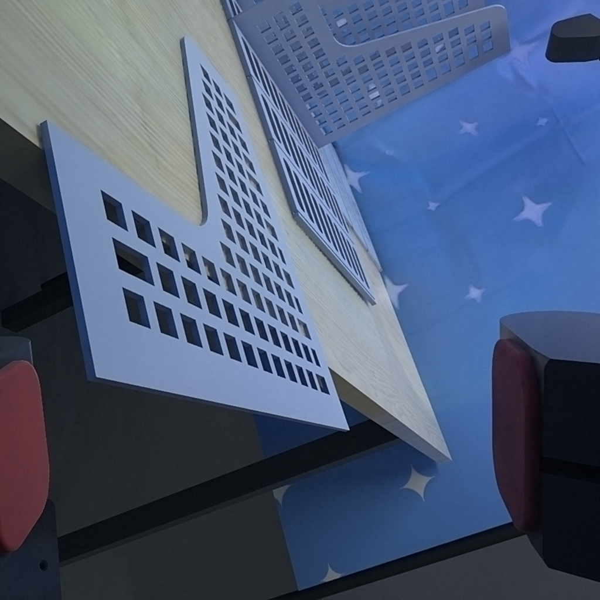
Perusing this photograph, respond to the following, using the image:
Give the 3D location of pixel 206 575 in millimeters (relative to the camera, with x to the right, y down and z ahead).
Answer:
(-238, 701, 1543)

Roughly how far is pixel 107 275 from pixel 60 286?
1.100m

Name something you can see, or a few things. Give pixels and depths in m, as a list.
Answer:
- slotted rectangular panel (292, 154): 0.626 m

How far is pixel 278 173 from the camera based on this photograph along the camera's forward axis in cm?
53.2

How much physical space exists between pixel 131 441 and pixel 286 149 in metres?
1.082

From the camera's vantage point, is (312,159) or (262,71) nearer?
(262,71)

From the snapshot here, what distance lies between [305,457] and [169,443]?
843 millimetres

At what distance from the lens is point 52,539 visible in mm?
562

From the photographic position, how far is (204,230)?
0.283 metres

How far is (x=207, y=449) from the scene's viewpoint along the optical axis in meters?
1.823

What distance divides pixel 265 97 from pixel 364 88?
203mm

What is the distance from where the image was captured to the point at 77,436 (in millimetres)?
1303

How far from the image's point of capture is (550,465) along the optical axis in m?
0.107

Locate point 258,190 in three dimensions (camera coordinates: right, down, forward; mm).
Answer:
(-29, -78, 431)

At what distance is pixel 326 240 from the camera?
58.5cm

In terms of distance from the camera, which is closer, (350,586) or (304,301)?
(304,301)

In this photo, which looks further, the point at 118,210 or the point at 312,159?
the point at 312,159

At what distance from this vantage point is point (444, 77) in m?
0.777
